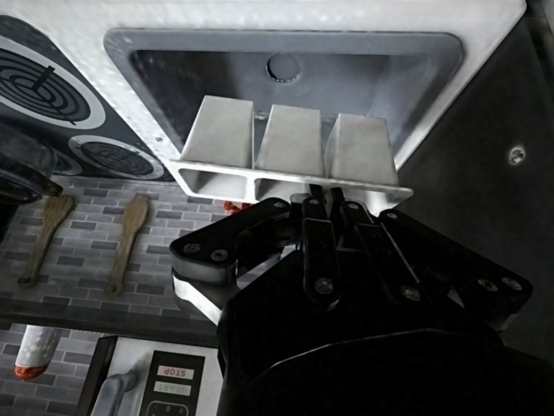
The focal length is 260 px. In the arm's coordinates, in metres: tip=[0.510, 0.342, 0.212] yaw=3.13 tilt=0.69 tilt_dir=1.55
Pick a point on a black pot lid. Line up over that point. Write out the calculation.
Black pot lid: pixel (22, 194)
Spot straight below the gripper: (325, 20)
Error right in the picture ≈ -0.328 m
Error up in the picture ≈ -0.155 m
Picture right, in the arm's axes = (cos(yaw), sin(yaw)) = (cos(3.13), sin(3.13)) = (-1.000, 0.012)
Picture up, in the arm's axes = (-sin(yaw), cos(yaw)) = (-0.012, -1.000)
Move = error right × picture right + error up × picture up = -0.328 × (-1.000, 0.012) + (-0.155) × (-0.012, -1.000) = (0.330, 0.151) m
Target = tip + move = (0.510, 0.342) + (0.330, 0.151) = (0.840, 0.493) m
Distance to move = √(0.330² + 0.151²) = 0.363 m
Already lined up (within 0.02 m)? 0.363 ≥ 0.02, so no
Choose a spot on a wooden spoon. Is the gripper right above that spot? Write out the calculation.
Wooden spoon: pixel (136, 216)
Spot straight below the gripper: (325, 20)
Error right in the picture ≈ -0.236 m
Error up in the picture ≈ -0.245 m
Picture right, in the arm's axes = (cos(yaw), sin(yaw)) = (cos(3.13), sin(3.13)) = (-1.000, 0.012)
Picture up, in the arm's axes = (-sin(yaw), cos(yaw)) = (-0.012, -1.000)
Move = error right × picture right + error up × picture up = -0.236 × (-1.000, 0.012) + (-0.245) × (-0.012, -1.000) = (0.239, 0.242) m
Target = tip + move = (0.510, 0.342) + (0.239, 0.242) = (0.749, 0.584) m
Distance to move = √(0.239² + 0.242²) = 0.340 m
Lined up (within 0.02 m)? 0.340 ≥ 0.02, so no
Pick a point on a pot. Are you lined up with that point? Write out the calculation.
Pot: pixel (22, 151)
Spot straight below the gripper: (325, 20)
Error right in the picture ≈ -0.325 m
Error up in the picture ≈ -0.128 m
Picture right, in the arm's axes = (cos(yaw), sin(yaw)) = (cos(3.13), sin(3.13)) = (-1.000, 0.012)
Picture up, in the arm's axes = (-sin(yaw), cos(yaw)) = (-0.012, -1.000)
Move = error right × picture right + error up × picture up = -0.325 × (-1.000, 0.012) + (-0.128) × (-0.012, -1.000) = (0.327, 0.124) m
Target = tip + move = (0.510, 0.342) + (0.327, 0.124) = (0.837, 0.466) m
Distance to move = √(0.327² + 0.124²) = 0.350 m
Lined up (within 0.02 m)? 0.350 ≥ 0.02, so no
